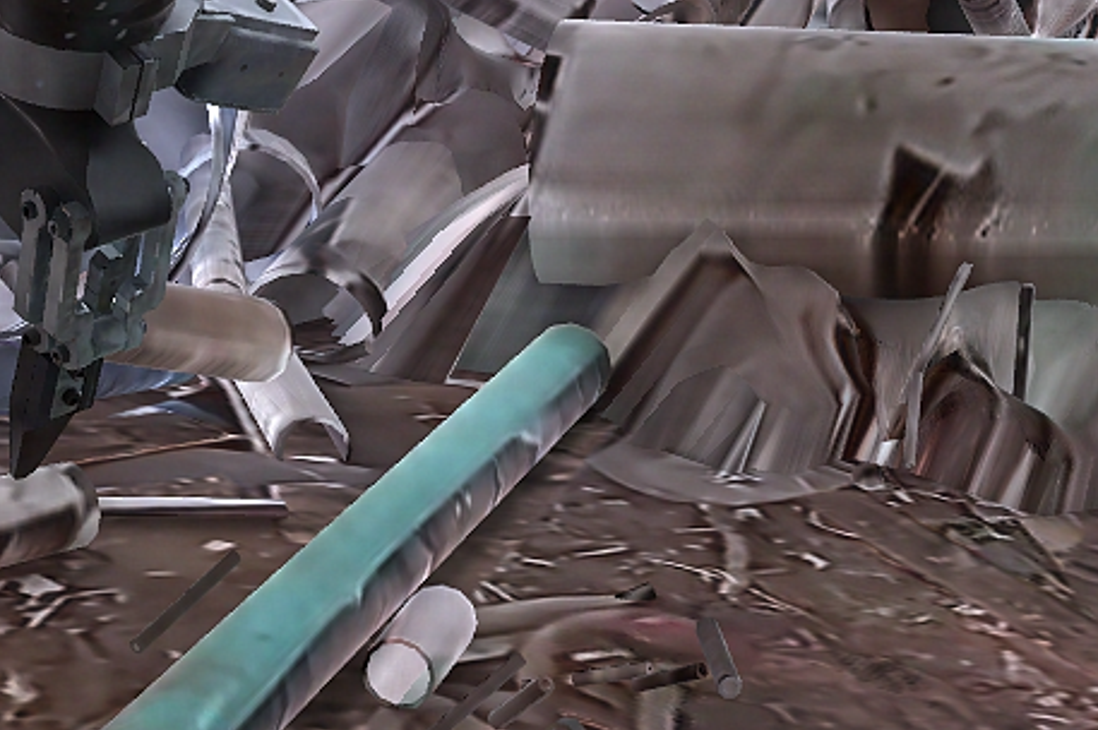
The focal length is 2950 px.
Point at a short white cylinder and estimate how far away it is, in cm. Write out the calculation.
Pixel: (428, 618)
Opposite edges: (389, 622), (449, 670)
Size in the image = √((449 − 389)² + (670 − 622)²) = 77 px
Actual size ≈ 2.1 cm
Depth = focal length × actual size / size in the image = 2950 × 2.1 / 77 = 80.5 cm
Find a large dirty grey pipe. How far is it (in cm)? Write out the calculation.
Pixel: (854, 188)
Opposite edges: (845, 294), (855, 31)
Size in the image = √((855 − 845)² + (294 − 31)²) = 263 px
Actual size ≈ 9.3 cm
Depth = focal length × actual size / size in the image = 2950 × 9.3 / 263 = 104.3 cm
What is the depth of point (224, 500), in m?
0.937
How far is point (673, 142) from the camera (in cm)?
103.3
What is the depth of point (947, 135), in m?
1.011
